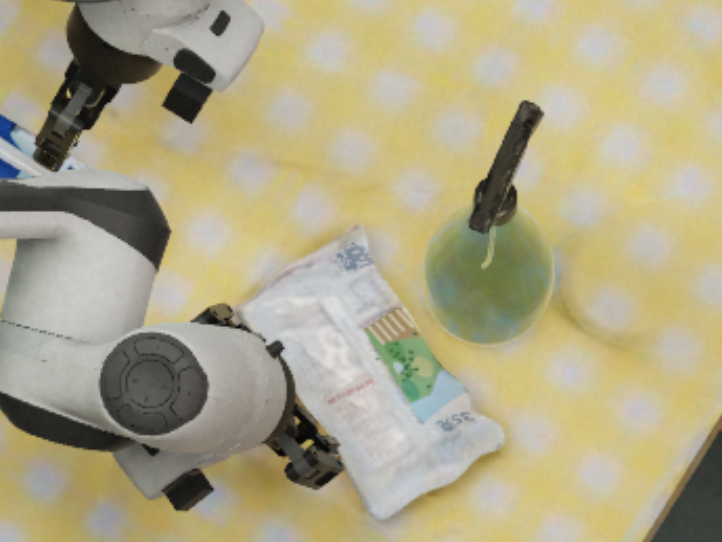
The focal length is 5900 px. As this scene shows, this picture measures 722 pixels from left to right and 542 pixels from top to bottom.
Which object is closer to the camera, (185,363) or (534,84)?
(185,363)

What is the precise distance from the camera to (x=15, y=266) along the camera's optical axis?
13.036 feet

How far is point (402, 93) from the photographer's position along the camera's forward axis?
172.53 inches

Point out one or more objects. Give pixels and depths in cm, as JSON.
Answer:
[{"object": "green spray bottle", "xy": [488, 291], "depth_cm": 421.2}]

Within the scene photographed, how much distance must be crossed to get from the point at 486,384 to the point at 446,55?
0.827ft

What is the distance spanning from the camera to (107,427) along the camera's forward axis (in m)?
3.938

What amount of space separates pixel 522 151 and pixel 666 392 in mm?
327

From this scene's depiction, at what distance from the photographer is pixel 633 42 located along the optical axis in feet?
14.406

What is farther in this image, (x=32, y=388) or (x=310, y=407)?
(x=310, y=407)

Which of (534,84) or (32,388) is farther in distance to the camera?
(534,84)

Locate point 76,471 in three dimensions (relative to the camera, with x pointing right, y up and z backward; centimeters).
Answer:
(-20.8, -14.7, -431.3)

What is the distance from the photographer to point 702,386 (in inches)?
170.36

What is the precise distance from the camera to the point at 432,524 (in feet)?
14.117

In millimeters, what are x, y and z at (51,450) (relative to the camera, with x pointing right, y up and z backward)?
(-227, -132, -4317)

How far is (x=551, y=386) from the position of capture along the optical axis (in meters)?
4.328

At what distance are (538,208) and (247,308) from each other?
22.9 cm

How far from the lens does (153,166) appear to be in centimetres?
436.9

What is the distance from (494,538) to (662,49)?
39.1cm
